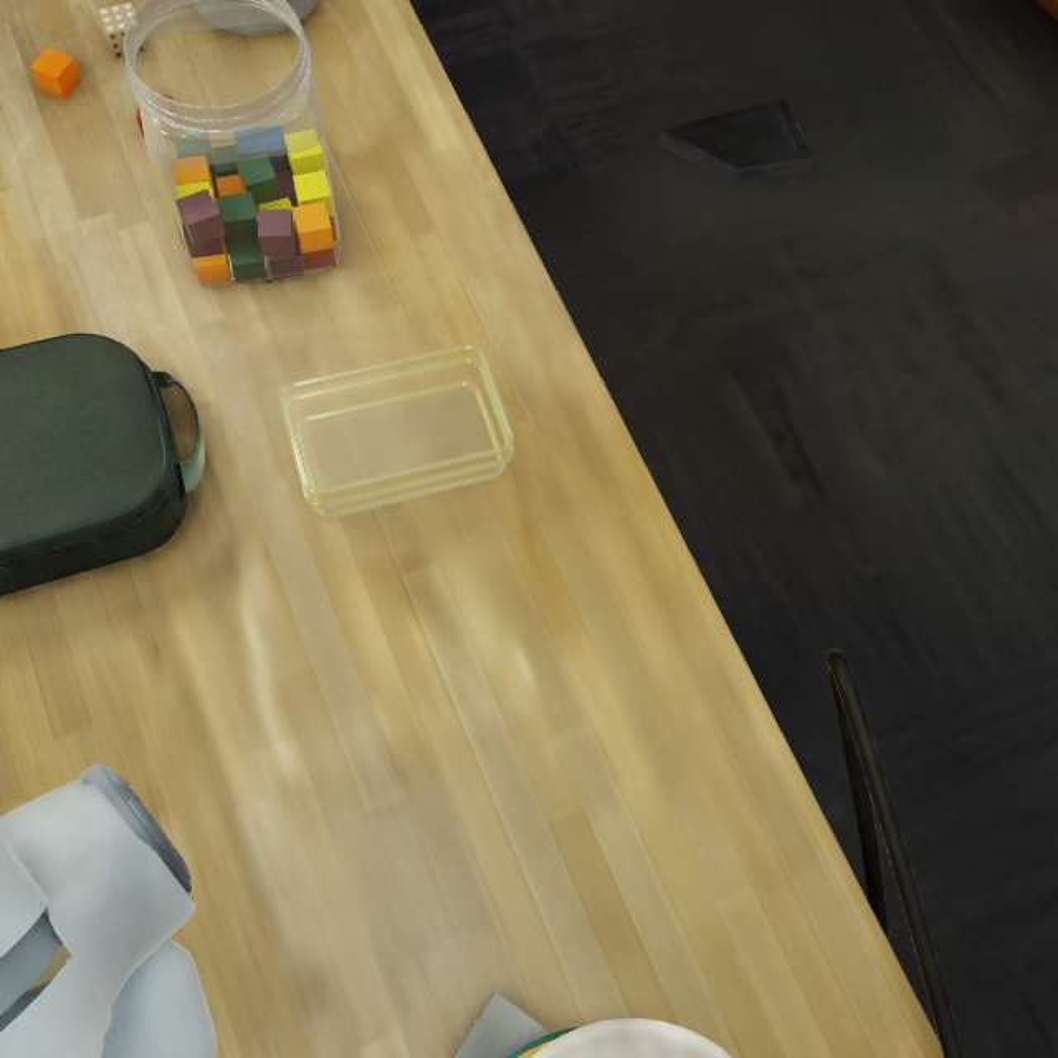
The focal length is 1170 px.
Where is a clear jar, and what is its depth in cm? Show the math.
Pixel: (233, 205)
Opposite edges: (147, 149), (322, 121)
Apparent size = sqrt((322 - 147)**2 + (149 - 121)**2) = 177 px
Actual size ~ 11.8 cm
Distance = focal length * actual size / apparent size = 1170 * 11.8 / 177 = 78.0 cm
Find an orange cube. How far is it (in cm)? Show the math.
Pixel: (61, 78)
Opposite edges: (41, 90), (70, 56)
Apparent size = sqrt((70 - 41)**2 + (90 - 56)**2) = 45 px
Actual size ~ 4.0 cm
Distance = focal length * actual size / apparent size = 1170 * 4.0 / 45 = 104.0 cm
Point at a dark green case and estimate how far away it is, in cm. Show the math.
Pixel: (75, 432)
Opposite edges: (102, 335), (102, 567)
Apparent size = 567 - 335 = 232 px
Actual size ~ 16.3 cm
Distance = focal length * actual size / apparent size = 1170 * 16.3 / 232 = 82.2 cm
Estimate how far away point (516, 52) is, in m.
2.01
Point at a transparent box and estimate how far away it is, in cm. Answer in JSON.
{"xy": [405, 488], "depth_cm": 82.8}
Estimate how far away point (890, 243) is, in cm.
190.5
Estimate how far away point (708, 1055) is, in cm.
64.6
